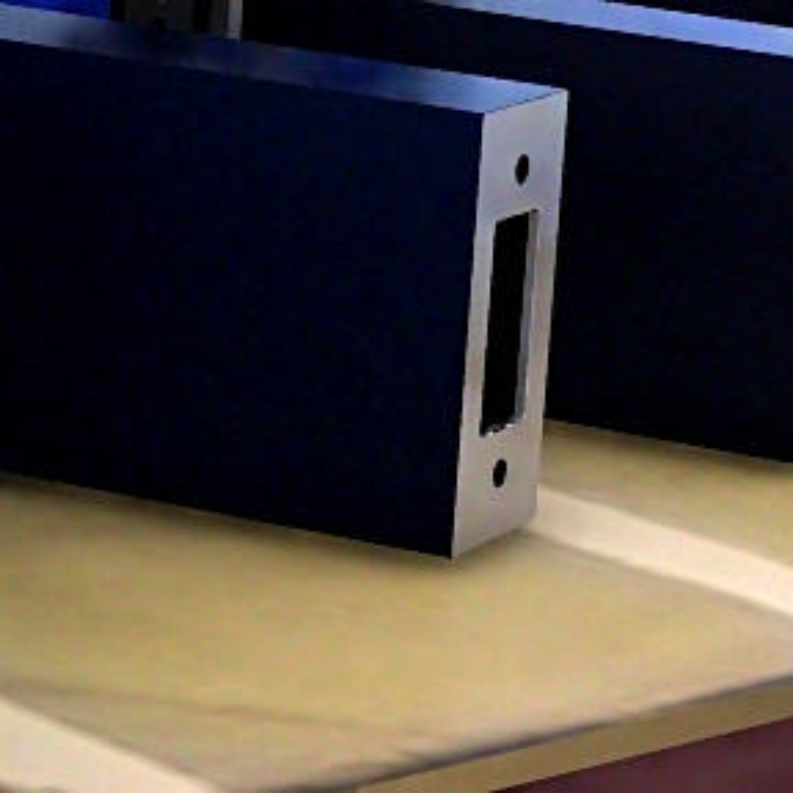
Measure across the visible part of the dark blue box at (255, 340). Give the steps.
Physical span ≈ 8.1 cm
Endpoints: (229, 514), (300, 49)
Apparent span = √((300 - 229)² + (514 - 49)²) = 470 px
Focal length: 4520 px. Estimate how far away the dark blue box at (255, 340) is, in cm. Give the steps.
Depth = focal length × physical span / apparent span = 4520 × 8.1 / 470 = 77.9 cm
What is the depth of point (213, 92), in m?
0.762
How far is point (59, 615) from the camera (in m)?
0.715
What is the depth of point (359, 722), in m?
0.673
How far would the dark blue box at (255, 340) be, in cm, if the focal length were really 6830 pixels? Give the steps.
Depth = focal length × physical span / apparent span = 6830 × 8.1 / 470 = 117.7 cm
